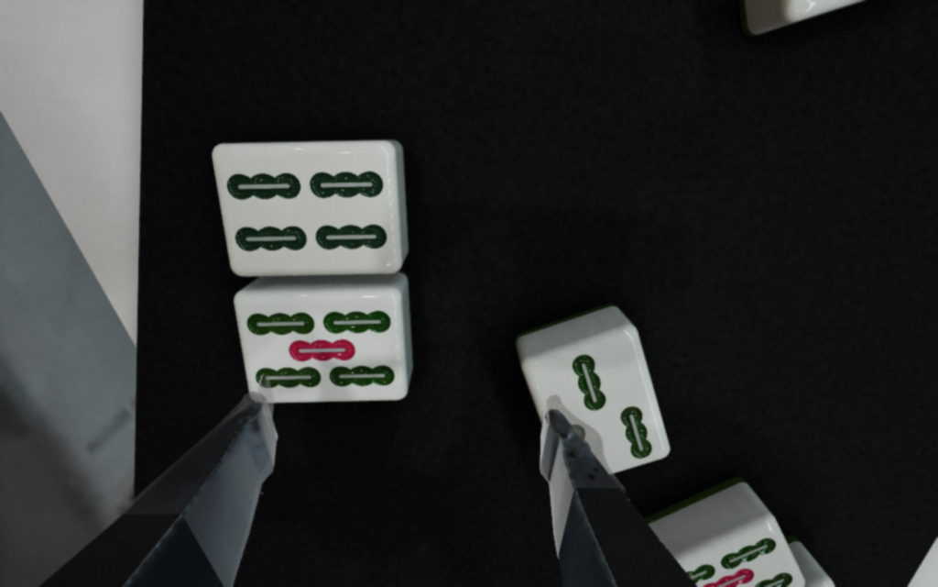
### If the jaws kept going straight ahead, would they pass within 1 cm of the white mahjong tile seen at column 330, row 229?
No.

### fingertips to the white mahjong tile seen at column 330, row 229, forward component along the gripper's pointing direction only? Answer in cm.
4 cm.

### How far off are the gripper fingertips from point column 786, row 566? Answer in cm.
14 cm.

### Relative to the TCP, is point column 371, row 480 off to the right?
No.

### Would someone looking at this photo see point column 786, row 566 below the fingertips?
Yes.

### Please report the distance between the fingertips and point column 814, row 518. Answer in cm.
16 cm.

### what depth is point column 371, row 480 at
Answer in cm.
17 cm.

